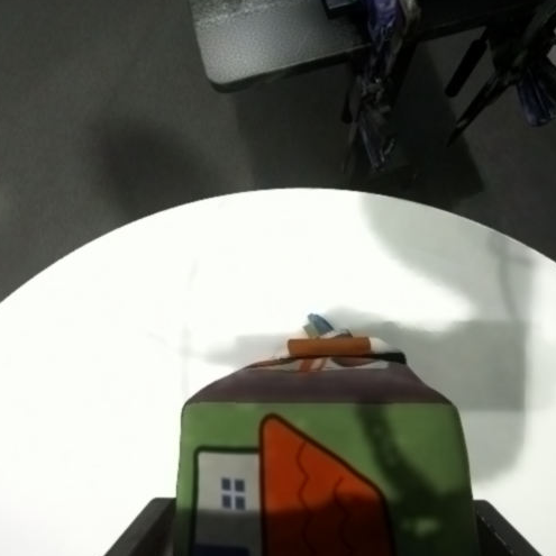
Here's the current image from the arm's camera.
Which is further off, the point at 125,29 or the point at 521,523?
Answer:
The point at 125,29 is further.
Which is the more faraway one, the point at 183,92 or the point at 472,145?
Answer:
The point at 183,92 is the more distant one.
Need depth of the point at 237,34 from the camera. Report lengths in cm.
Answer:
I'd say 31.8 centimetres.
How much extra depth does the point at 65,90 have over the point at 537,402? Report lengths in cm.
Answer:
Roughly 107.2 centimetres farther from the camera.
